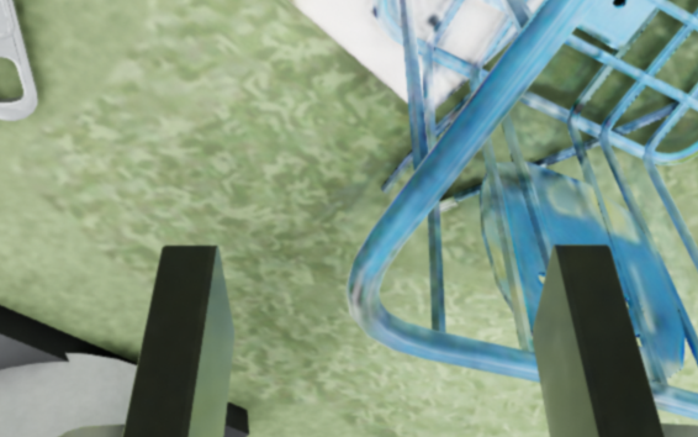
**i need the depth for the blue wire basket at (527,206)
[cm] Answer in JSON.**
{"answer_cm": 33}

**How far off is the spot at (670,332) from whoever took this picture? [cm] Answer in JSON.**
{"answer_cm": 33}

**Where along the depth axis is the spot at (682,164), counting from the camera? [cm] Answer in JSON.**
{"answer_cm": 44}

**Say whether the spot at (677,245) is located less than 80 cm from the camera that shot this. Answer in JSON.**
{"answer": true}

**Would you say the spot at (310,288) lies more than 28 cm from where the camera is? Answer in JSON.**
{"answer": true}

